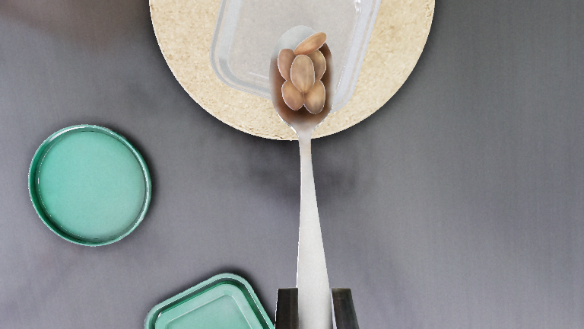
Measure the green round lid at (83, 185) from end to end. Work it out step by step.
True size ≈ 8.9 cm
Endpoints: (28, 185), (151, 185)
Size in pixels = 151 − 28 = 123 px
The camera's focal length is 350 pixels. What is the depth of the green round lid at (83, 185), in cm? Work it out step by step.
Distance from the camera = focal length × true size / size in pixels = 350 × 8.9 / 123 = 25.3 cm
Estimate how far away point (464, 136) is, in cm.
24.9
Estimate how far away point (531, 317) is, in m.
0.270
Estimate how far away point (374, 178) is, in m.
0.254
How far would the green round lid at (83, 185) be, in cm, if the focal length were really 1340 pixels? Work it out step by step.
Distance from the camera = focal length × true size / size in pixels = 1340 × 8.9 / 123 = 97.0 cm
